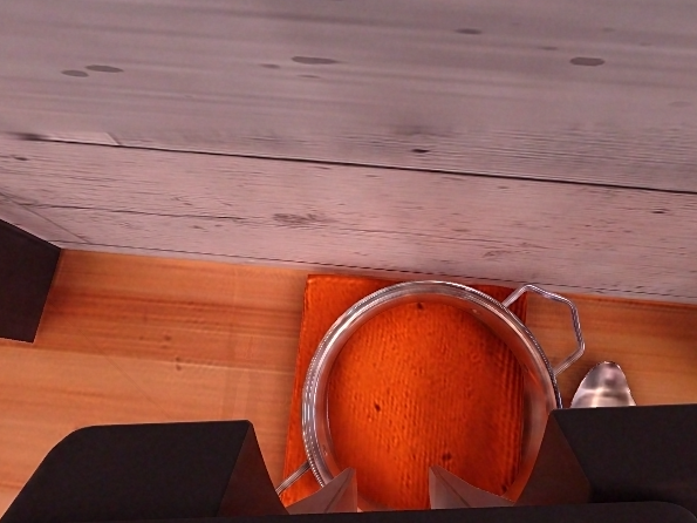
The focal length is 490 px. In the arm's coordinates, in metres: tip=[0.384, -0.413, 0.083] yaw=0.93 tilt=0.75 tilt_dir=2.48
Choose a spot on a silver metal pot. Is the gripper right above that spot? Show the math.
Silver metal pot: pixel (316, 393)
Where the gripper would land: (386, 458)
Gap right in the image ≈ -0.027 m
Gap up in the image ≈ 0.026 m
Image right, in the arm's axes = (cos(yaw), sin(yaw)) = (cos(0.93), sin(0.93)) = (0.598, 0.802)
Image up, in the arm's axes = (-sin(yaw), cos(yaw)) = (-0.802, 0.598)
Move = gap right · image right + gap up · image up = -0.027 · (0.598, 0.802) + 0.026 · (-0.802, 0.598) = (-0.037, -0.006) m
Goal = tip + move = (0.384, -0.413) + (-0.037, -0.006) = (0.347, -0.419) m
Distance to move = √((-0.037)² + (-0.006)²) = 0.037 m
Lined up (within 0.02 m)? 0.037 ≥ 0.02, so no
